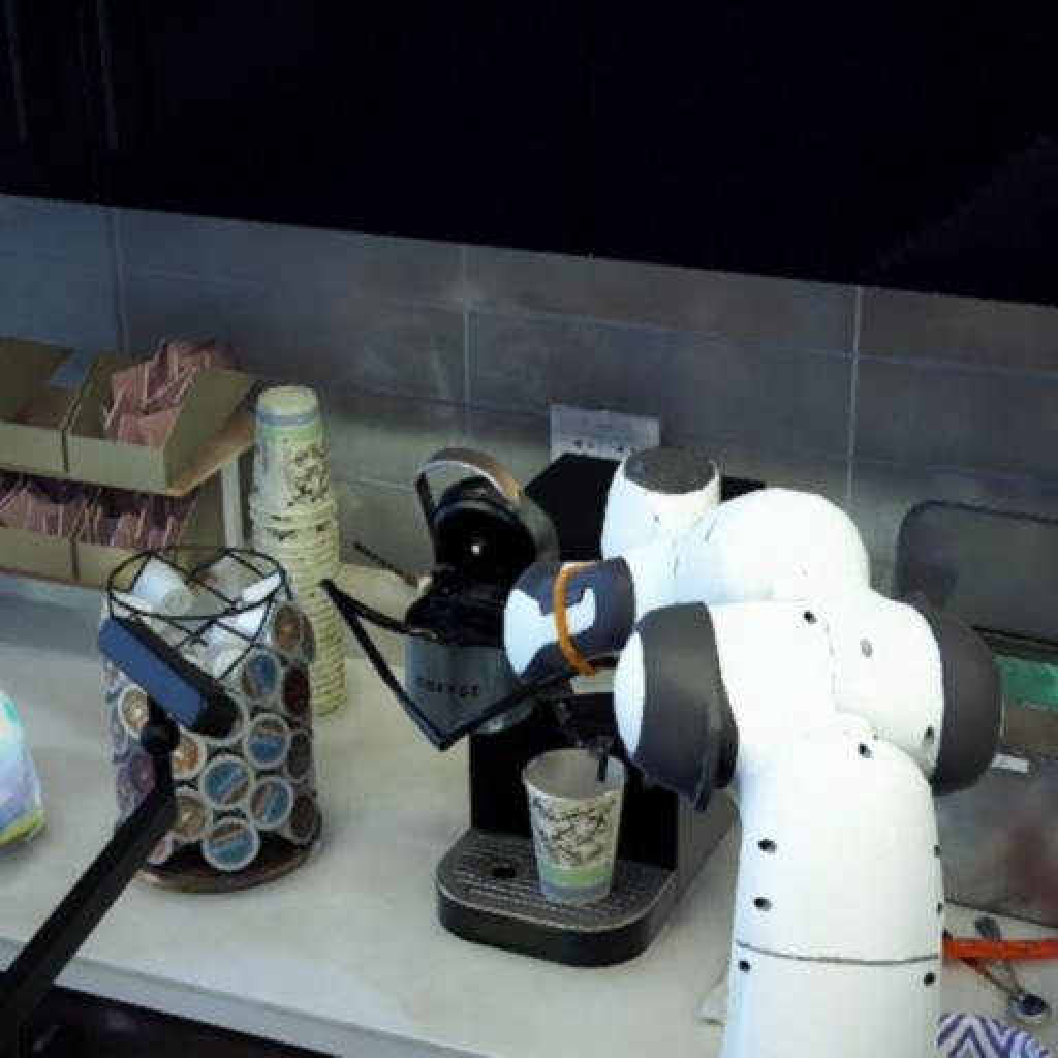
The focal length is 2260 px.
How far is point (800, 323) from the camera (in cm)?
214.2
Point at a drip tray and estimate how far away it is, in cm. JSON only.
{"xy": [511, 864], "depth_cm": 200.9}
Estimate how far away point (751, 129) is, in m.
1.725
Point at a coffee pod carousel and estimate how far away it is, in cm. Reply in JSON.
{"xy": [158, 594], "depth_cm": 205.1}
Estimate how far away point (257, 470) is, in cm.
225.3
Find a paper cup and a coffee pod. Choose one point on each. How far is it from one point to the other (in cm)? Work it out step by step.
Paper cup: pixel (565, 829), depth ≈ 190.6 cm
Coffee pod: pixel (222, 778), depth ≈ 199.0 cm
Gap in the image plane ≈ 30.3 cm
Depth gap = 199.0 − 190.6 = 8.4 cm
Distance = √(gap in the image plane² + depth gap²) = √(30.3² + 8.4²) = 31.4 cm
